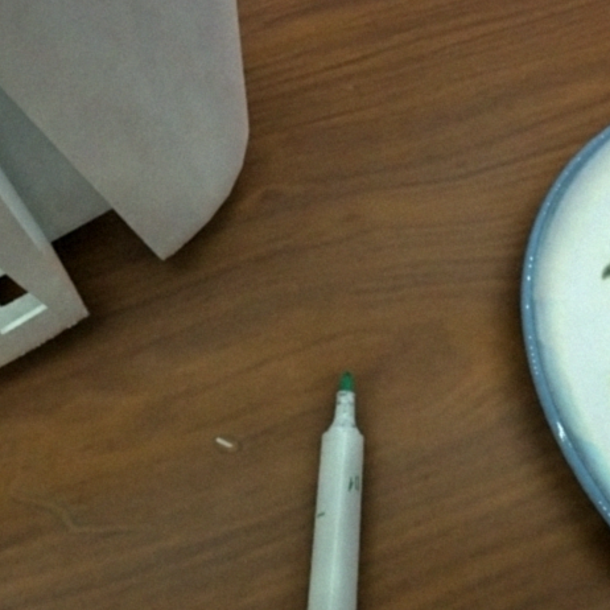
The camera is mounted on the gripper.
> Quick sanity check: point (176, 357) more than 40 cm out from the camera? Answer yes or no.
no
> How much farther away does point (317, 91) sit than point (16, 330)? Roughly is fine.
8 cm
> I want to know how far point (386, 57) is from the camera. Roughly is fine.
25 cm
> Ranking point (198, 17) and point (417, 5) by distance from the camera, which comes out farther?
point (417, 5)
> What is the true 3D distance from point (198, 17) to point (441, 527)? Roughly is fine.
15 cm
